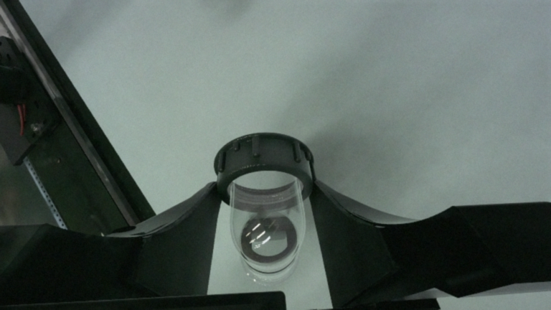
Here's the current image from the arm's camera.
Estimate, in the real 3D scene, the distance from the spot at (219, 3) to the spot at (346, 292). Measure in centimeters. Best guess: 34.2 centimeters.
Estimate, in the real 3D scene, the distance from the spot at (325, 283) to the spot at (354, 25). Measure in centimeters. Best guess: 30.8 centimeters.
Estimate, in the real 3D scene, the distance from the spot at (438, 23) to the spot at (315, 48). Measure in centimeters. Best guess: 13.0 centimeters.
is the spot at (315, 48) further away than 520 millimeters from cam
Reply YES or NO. NO
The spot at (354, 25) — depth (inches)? 9.3 inches or so.
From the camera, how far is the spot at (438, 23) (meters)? Approximately 0.217 meters.
